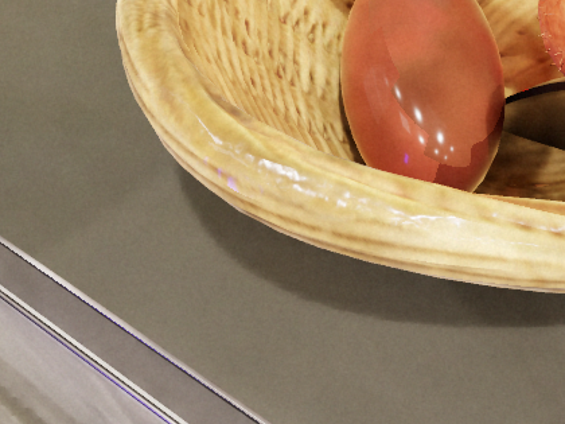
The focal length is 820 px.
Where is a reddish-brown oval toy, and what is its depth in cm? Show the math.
Location: (424, 63)
Endpoints: (341, 49), (504, 89)
Span in pixels = sqrt((504 - 341)^2 + (89 - 49)^2) = 168 px
Real span: about 3.7 cm
Depth = focal length * real span / span in pixels = 820 * 3.7 / 168 = 18.1 cm
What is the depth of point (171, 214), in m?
0.203
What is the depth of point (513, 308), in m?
0.171
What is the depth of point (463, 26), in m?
0.173
